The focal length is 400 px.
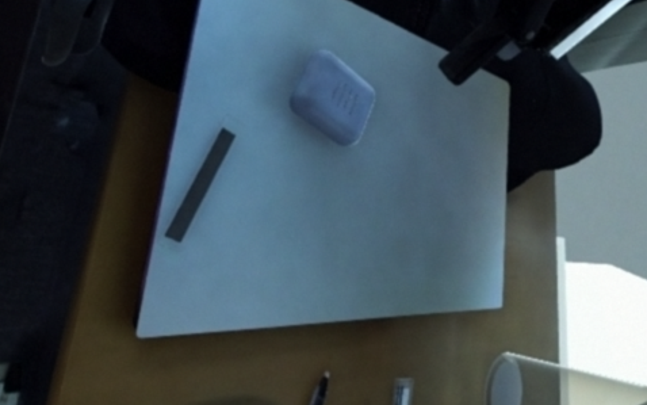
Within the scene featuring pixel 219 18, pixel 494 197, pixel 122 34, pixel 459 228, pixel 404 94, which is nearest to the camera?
pixel 122 34

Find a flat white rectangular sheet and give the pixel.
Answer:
(336,233)

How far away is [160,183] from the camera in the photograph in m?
0.197

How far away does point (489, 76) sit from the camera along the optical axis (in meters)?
0.347

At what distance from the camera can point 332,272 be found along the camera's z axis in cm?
25.5

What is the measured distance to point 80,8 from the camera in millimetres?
176

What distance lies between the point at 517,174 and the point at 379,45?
0.216 meters

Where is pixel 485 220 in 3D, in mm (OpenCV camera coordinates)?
(134, 8, 353)

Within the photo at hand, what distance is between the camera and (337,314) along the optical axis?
10.24 inches

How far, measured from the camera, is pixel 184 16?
190mm

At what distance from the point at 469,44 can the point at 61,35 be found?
23.0cm

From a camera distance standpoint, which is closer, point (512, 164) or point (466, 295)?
point (466, 295)

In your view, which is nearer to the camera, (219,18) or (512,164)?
(219,18)

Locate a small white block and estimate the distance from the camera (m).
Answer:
[340, 98], 0.219 m

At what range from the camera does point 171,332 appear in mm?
198

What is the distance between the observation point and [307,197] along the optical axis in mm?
238

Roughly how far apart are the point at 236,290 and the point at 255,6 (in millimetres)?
151

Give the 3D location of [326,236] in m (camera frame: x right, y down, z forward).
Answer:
(0.001, 0.015, 0.250)

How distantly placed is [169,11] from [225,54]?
3.5 cm
